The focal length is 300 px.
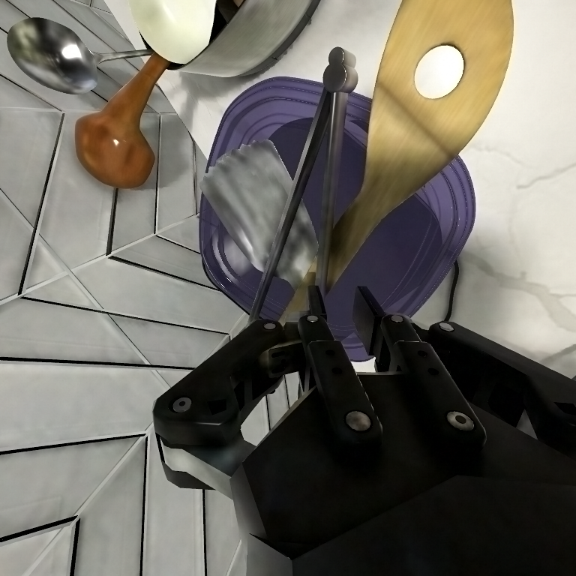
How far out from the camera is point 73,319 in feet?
0.814

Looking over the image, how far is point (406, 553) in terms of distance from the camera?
3.7cm

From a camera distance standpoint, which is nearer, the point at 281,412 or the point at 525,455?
the point at 525,455

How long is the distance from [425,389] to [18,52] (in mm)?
391

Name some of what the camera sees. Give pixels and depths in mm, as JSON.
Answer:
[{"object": "orange-brown ladle", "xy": [116, 163], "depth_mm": 292}, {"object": "steel ladle", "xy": [52, 64], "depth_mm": 276}]

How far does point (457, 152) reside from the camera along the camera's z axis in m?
0.147

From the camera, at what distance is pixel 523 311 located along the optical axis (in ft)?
1.431

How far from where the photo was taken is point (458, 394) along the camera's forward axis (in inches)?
3.19

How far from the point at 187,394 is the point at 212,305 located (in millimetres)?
302

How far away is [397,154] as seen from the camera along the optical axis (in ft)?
0.511

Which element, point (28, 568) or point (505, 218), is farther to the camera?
point (505, 218)

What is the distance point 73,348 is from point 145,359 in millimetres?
61

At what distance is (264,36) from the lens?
1.009 feet

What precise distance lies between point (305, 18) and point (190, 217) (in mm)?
269

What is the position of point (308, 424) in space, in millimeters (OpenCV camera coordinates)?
(5, 37, 80)

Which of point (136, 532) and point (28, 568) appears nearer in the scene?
point (28, 568)

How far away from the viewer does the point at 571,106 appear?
32.2cm

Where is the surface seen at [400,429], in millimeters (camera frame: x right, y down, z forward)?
(30, 37, 79)
